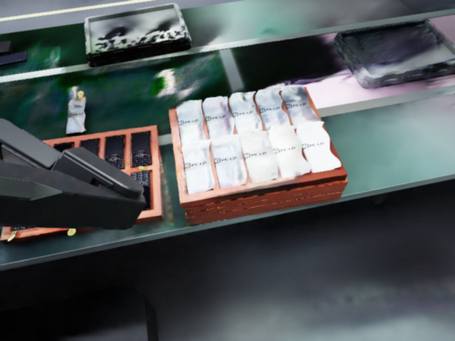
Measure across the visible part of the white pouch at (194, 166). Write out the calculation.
True size ≈ 6.5 cm
Opposite edges: (184, 167), (210, 165)
Size in the image = √((210 - 184)² + (167 - 165)²) = 26 px
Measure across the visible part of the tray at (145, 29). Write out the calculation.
True size ≈ 39.0 cm
Opposite edges: (85, 40), (184, 22)
Size in the image = √((184 - 85)² + (40 - 22)²) = 101 px
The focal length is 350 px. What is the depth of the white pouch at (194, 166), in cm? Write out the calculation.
Distance = focal length × true size / size in the image = 350 × 6.5 / 26 = 87.5 cm
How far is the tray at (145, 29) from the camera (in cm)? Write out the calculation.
Distance = focal length × true size / size in the image = 350 × 39.0 / 101 = 135.1 cm
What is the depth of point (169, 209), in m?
0.947
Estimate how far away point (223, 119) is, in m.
0.957
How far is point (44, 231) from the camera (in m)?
0.890
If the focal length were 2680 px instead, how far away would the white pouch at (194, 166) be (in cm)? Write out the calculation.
Distance = focal length × true size / size in the image = 2680 × 6.5 / 26 = 670.0 cm
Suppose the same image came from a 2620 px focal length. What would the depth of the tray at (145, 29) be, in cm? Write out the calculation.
Distance = focal length × true size / size in the image = 2620 × 39.0 / 101 = 1011.7 cm
